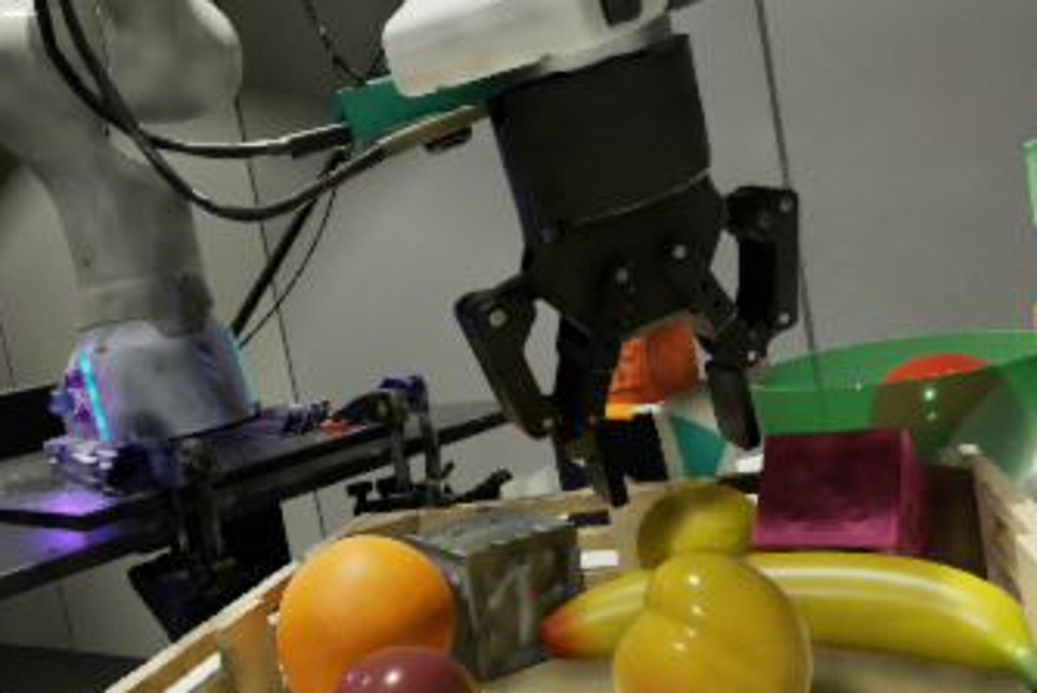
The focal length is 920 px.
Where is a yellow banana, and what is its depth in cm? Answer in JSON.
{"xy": [842, 610], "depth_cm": 32.2}
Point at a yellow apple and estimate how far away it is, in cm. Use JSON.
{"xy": [706, 657], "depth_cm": 26.0}
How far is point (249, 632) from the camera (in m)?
0.362
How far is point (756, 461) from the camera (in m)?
0.673
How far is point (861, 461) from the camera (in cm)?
35.6
